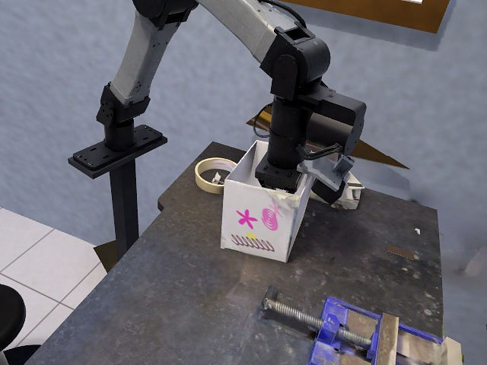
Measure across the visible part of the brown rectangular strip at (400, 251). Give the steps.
Physical span ≈ 4.7 cm
Edge pixels: (387, 247), (413, 256)
Apparent span = √((413 - 387)² + (256 - 247)²) = 28 px
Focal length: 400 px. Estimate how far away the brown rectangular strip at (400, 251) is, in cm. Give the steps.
Distance from the camera = focal length · physical span / apparent span = 400 · 4.7 / 28 = 67.1 cm
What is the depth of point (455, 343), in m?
0.522
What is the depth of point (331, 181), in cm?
58.7
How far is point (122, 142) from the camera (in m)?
0.841
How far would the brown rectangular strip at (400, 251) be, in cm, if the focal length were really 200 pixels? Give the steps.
Distance from the camera = focal length · physical span / apparent span = 200 · 4.7 / 28 = 33.6 cm
